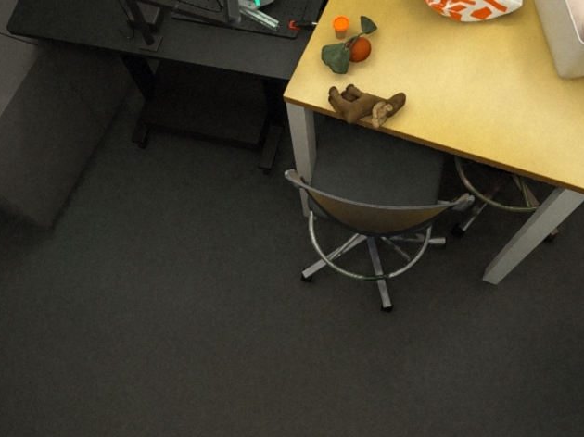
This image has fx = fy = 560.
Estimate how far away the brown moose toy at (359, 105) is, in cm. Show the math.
True size ≈ 20.8 cm
Endpoints: (328, 100), (397, 111)
Apparent size = √((397 − 328)² + (111 − 100)²) = 70 px
Depth = focal length × true size ÷ apparent size = 560 × 20.8 ÷ 70 = 166.4 cm
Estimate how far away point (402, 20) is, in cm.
173.5
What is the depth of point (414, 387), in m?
2.347
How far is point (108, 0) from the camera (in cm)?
201.9
